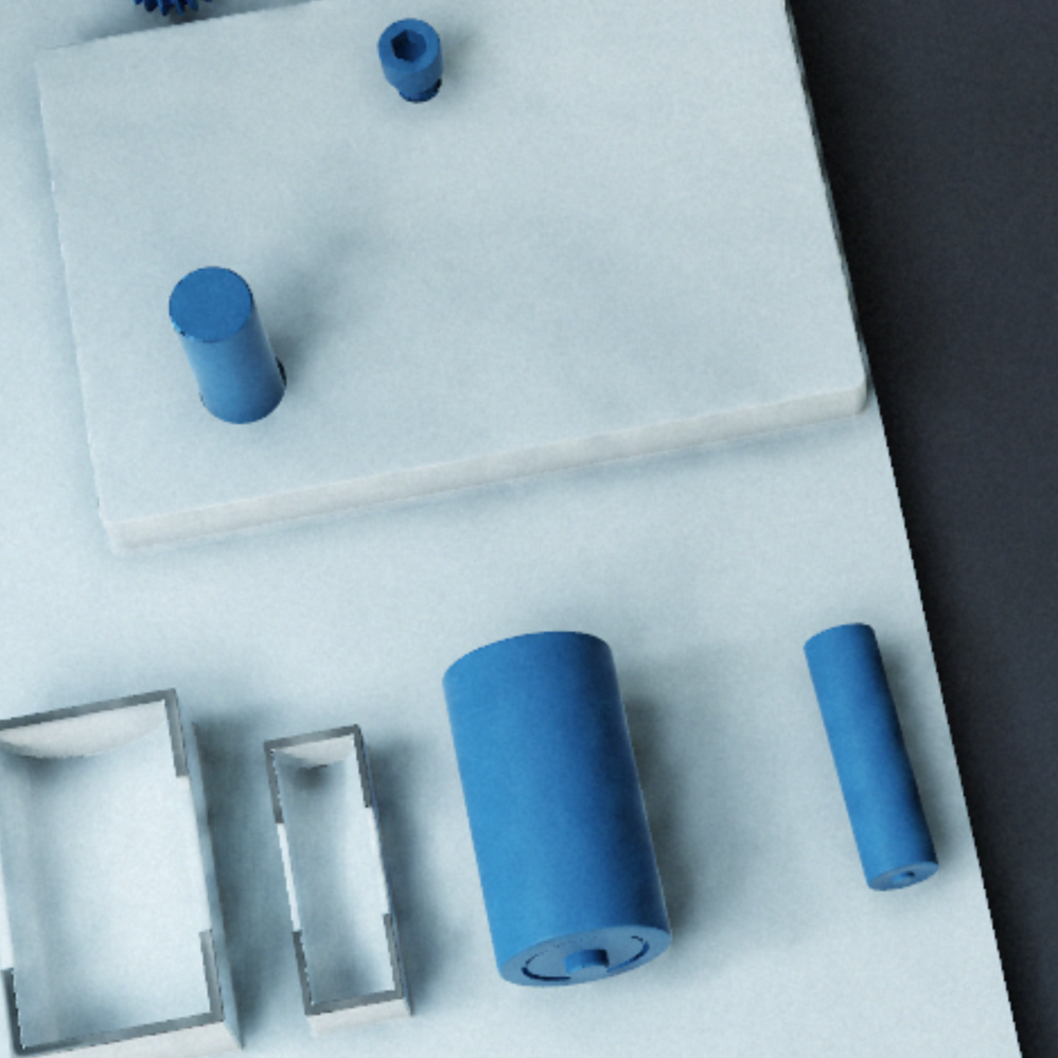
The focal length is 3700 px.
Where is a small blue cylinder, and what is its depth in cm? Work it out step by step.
Pixel: (416, 48)
Edge pixels: (402, 20), (422, 101)
Size in pixels = √((422 - 402)² + (101 - 20)²) = 83 px
Physical size ≈ 1.7 cm
Distance = focal length · physical size / size in pixels = 3700 · 1.7 / 83 = 75.8 cm
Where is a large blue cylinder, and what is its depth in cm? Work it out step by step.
Pixel: (567, 923)
Edge pixels: (521, 635), (590, 980)
Size in pixels = √((590 - 521)² + (980 - 635)²) = 352 px
Physical size ≈ 6.5 cm
Distance = focal length · physical size / size in pixels = 3700 · 6.5 / 352 = 68.3 cm
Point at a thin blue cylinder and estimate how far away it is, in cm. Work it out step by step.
Pixel: (829, 655)
Edge pixels: (834, 627), (906, 886)
Size in pixels = √((906 - 834)² + (886 - 627)²) = 269 px
Physical size ≈ 5.1 cm
Distance = focal length · physical size / size in pixels = 3700 · 5.1 / 269 = 70.1 cm
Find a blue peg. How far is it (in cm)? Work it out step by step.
Pixel: (204, 334)
Edge pixels: (187, 359), (265, 331)
Size in pixels = √((265 - 187)² + (359 - 331)²) = 83 px
Physical size ≈ 1.5 cm
Distance = focal length · physical size / size in pixels = 3700 · 1.5 / 83 = 66.9 cm
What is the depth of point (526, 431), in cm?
71.3
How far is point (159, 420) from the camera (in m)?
0.715
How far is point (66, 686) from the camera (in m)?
0.712
